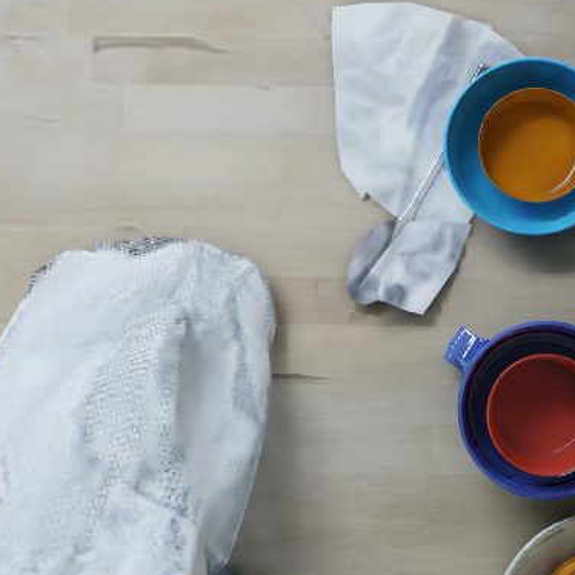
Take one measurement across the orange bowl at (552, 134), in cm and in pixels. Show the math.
Real size ≈ 7.8 cm
Opposite edges: (535, 87), (535, 202)
Size in pixels = 202 - 87 = 115 px
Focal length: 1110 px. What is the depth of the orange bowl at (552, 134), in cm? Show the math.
Depth = focal length * real size / size in pixels = 1110 * 7.8 / 115 = 75.3 cm
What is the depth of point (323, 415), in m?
0.749
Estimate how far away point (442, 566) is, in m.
0.738
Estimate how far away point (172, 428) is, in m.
0.624
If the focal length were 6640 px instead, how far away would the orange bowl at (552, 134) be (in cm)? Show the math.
Depth = focal length * real size / size in pixels = 6640 * 7.8 / 115 = 450.4 cm
